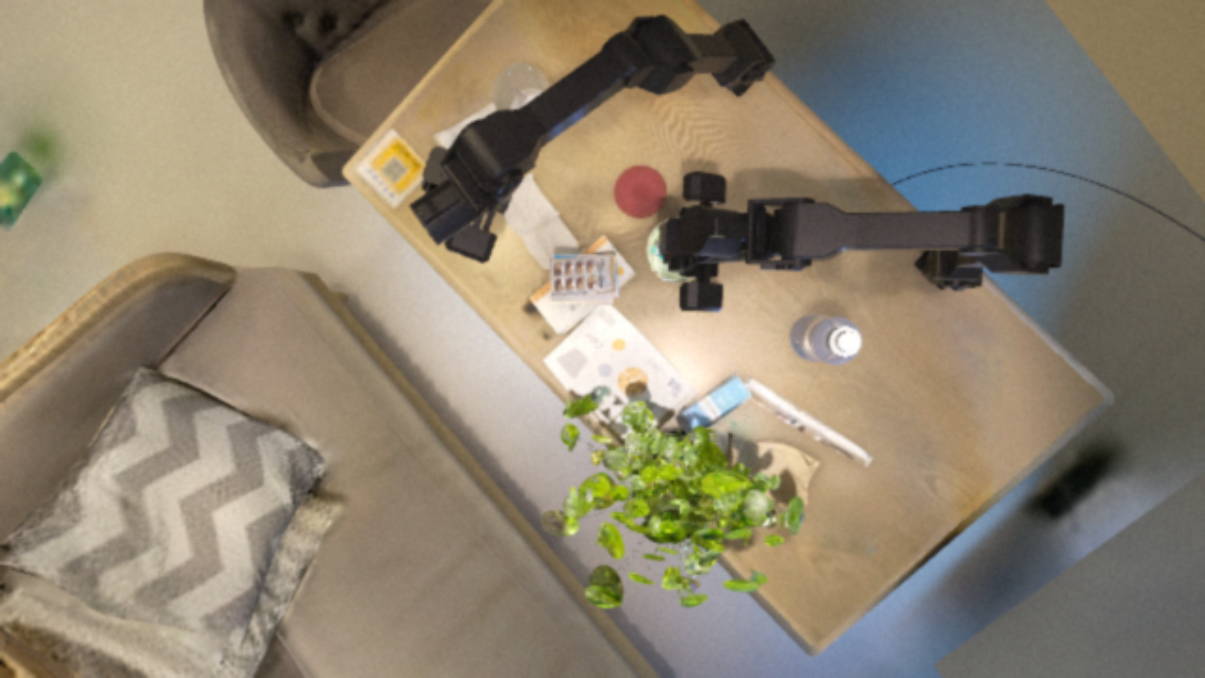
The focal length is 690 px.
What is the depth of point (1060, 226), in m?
0.740
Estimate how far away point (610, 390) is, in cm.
118.3
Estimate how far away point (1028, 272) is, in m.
0.739
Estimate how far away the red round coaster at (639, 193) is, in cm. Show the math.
Real size ≈ 8.8 cm
Opposite edges: (613, 192), (666, 192)
Apparent size = 666 - 613 = 53 px
Distance from the camera = focal length · real size / apparent size = 690 · 8.8 / 53 = 114.6 cm
